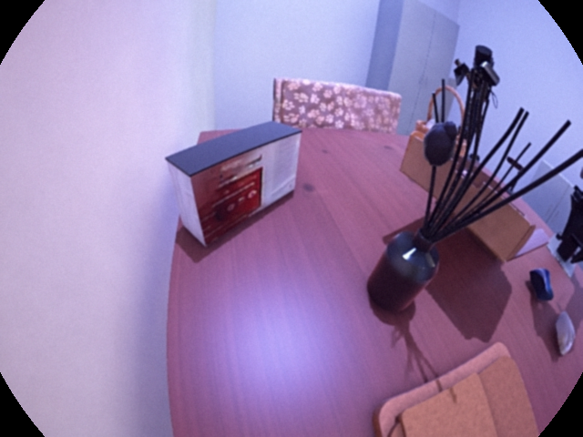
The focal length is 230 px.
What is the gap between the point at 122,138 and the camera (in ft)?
0.835

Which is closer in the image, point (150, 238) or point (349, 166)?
point (150, 238)

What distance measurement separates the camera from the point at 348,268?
28.3 centimetres

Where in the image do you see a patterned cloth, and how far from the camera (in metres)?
(308, 97), 0.642 metres

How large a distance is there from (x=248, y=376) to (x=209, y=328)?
6.5cm

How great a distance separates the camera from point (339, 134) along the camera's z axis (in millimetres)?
667

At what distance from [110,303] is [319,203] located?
0.344m

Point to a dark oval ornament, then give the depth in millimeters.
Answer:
[437,151], 152 millimeters

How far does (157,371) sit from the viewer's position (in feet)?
0.845

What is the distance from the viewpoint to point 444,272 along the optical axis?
0.284 meters

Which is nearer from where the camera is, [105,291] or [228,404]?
[228,404]

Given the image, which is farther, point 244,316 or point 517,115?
point 244,316

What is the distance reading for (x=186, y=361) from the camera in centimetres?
17.4

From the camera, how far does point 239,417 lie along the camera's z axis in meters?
0.142

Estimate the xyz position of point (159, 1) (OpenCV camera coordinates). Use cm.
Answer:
(-28.7, -47.4, 26.9)

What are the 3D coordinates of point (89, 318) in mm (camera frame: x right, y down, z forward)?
(-200, 99, 146)

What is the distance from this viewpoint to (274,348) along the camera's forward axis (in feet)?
0.652

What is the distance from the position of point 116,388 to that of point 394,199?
0.529 m

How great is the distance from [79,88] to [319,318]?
0.361 meters

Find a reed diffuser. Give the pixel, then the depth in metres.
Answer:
(408,266), 0.193 metres
